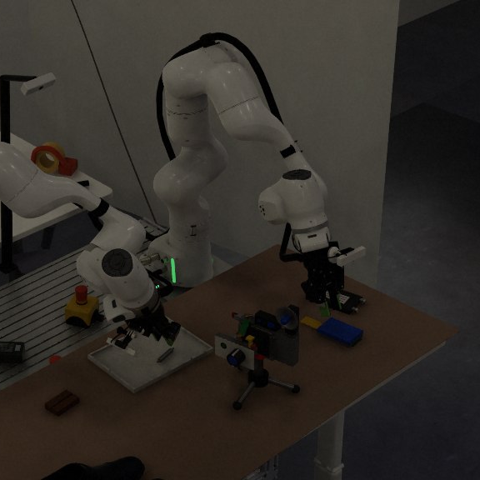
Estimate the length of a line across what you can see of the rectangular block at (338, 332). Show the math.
Actual size ≈ 10.0 cm
Endpoints: (321, 325), (359, 341)
Apparent size = √((359 - 321)² + (341 - 325)²) = 41 px
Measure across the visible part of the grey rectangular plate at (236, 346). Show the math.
Actual size ≈ 12.4 cm
Endpoints: (215, 337), (264, 358)
Apparent size = √((264 - 215)² + (358 - 337)²) = 53 px
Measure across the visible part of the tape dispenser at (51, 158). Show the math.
Actual size ≈ 14.1 cm
Endpoints: (37, 146), (71, 174)
Apparent size = √((71 - 37)² + (174 - 146)²) = 44 px
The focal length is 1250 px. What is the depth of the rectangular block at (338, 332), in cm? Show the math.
Depth = focal length × actual size / apparent size = 1250 × 10.0 / 41 = 304.9 cm
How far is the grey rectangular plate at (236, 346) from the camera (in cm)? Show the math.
Depth = focal length × actual size / apparent size = 1250 × 12.4 / 53 = 292.5 cm
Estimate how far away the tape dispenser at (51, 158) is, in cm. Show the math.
Depth = focal length × actual size / apparent size = 1250 × 14.1 / 44 = 400.6 cm
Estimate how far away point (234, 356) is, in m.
2.746
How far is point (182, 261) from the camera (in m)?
3.454
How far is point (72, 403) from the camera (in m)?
2.879
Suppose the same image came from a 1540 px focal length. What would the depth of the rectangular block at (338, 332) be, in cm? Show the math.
Depth = focal length × actual size / apparent size = 1540 × 10.0 / 41 = 375.6 cm
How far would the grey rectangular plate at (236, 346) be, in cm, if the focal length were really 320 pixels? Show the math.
Depth = focal length × actual size / apparent size = 320 × 12.4 / 53 = 74.9 cm
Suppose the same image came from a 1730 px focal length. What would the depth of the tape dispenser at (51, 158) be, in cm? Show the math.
Depth = focal length × actual size / apparent size = 1730 × 14.1 / 44 = 554.4 cm
